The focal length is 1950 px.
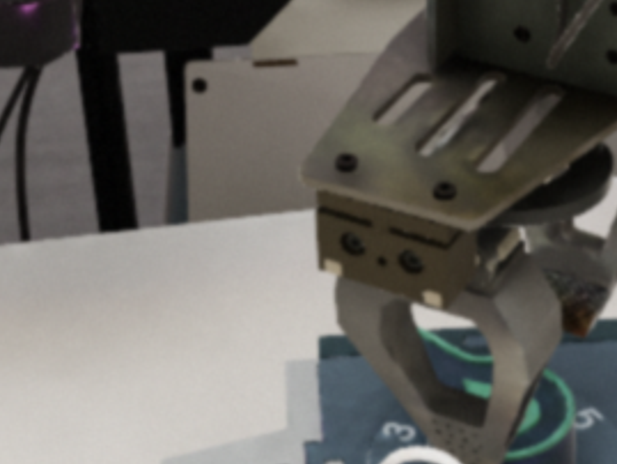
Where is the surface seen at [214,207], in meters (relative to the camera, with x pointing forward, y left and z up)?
(1.078, 0.052, 0.013)

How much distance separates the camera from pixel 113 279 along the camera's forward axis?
2.545ft

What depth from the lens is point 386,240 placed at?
0.423 meters

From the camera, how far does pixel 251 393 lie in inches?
28.19

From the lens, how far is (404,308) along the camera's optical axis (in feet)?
1.563

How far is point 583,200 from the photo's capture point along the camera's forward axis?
1.426 ft

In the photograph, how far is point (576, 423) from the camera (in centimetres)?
56.7

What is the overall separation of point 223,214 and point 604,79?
0.646 meters

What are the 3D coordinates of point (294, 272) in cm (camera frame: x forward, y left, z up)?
(77.4, 0.5, -1.6)

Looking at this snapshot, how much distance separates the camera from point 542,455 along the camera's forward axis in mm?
531

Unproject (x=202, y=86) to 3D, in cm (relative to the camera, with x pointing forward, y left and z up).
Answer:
(102.7, 5.5, 7.6)

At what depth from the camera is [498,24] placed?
45.2 cm

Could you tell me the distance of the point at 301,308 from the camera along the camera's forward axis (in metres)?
0.755
